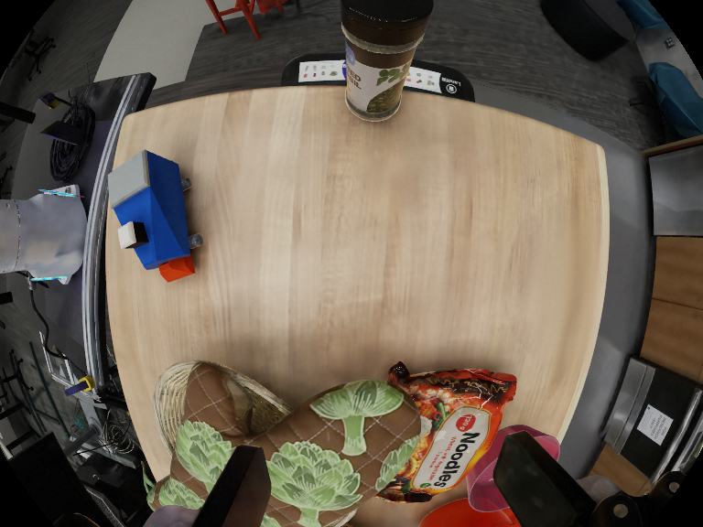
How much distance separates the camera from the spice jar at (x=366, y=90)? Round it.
17 cm
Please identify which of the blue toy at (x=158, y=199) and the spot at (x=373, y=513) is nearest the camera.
the blue toy at (x=158, y=199)
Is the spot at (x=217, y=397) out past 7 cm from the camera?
yes
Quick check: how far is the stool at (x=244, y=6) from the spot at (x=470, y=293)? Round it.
158 cm
